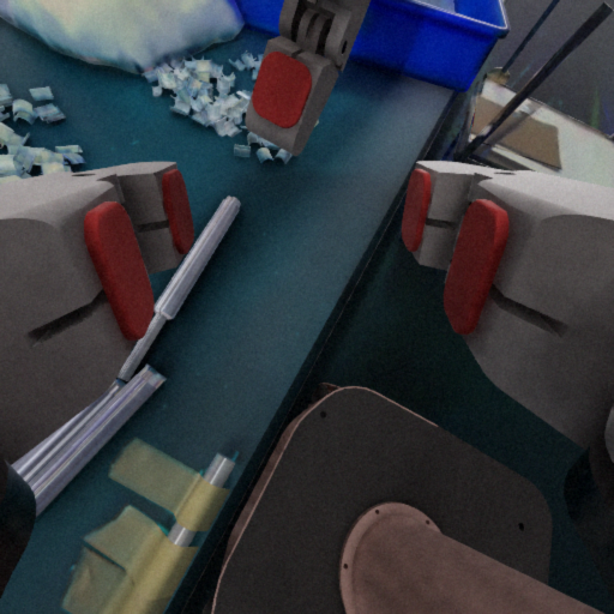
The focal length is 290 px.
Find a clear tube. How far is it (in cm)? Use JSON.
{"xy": [174, 298], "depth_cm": 16.3}
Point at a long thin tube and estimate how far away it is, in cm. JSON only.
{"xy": [62, 461], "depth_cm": 12.5}
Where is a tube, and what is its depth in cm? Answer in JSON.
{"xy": [149, 560], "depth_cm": 11.9}
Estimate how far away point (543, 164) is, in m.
0.81
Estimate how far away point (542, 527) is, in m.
0.52
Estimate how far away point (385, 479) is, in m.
0.51
